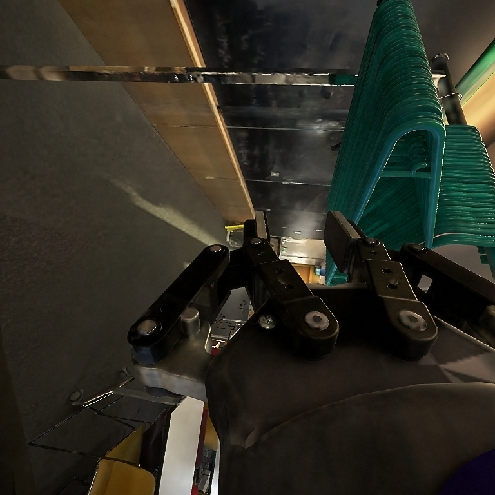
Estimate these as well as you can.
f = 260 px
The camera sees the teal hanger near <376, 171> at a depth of 26.5 centimetres.
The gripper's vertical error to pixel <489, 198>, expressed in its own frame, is 6.2 centimetres down.
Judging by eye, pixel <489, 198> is 38.2 centimetres from the camera.
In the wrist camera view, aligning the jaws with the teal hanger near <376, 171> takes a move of 10.4 centimetres right and 0.3 centimetres up.
